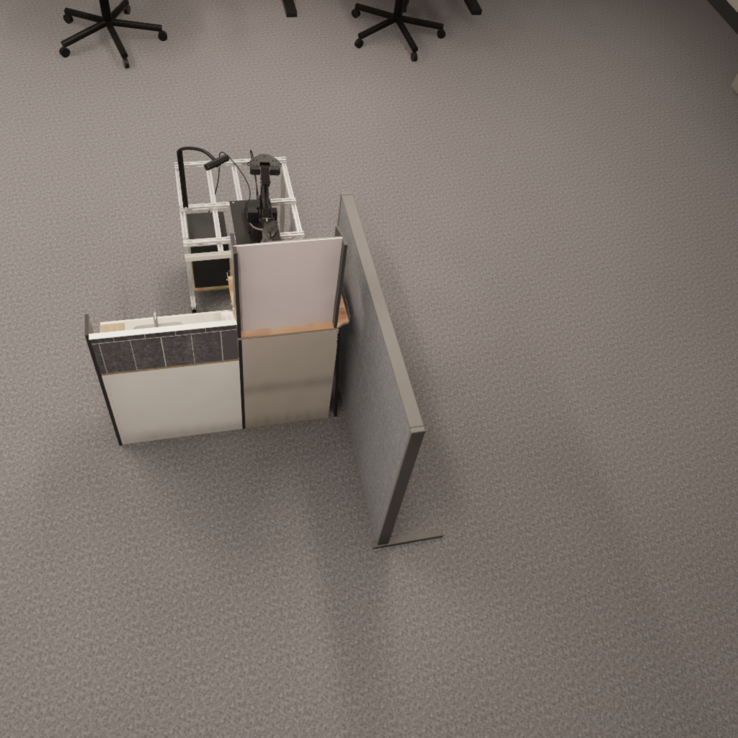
Seen from the camera, the spot at pixel (409, 568) lies at a depth of 9 feet.
Of the spot at pixel (666, 421) and the spot at pixel (391, 538), the one farther from the camera is the spot at pixel (666, 421).
Looking through the camera, the spot at pixel (202, 734) is about 8 feet away.
The estimated depth of the spot at pixel (80, 212) from the camera is 12 feet.
Between the spot at pixel (473, 228) and the spot at pixel (261, 291), the distance is 6 feet.
In camera coordinates, the spot at pixel (473, 228) has a depth of 13 feet.
The spot at pixel (80, 212) and the spot at pixel (666, 421) sit about 10 feet from each other.
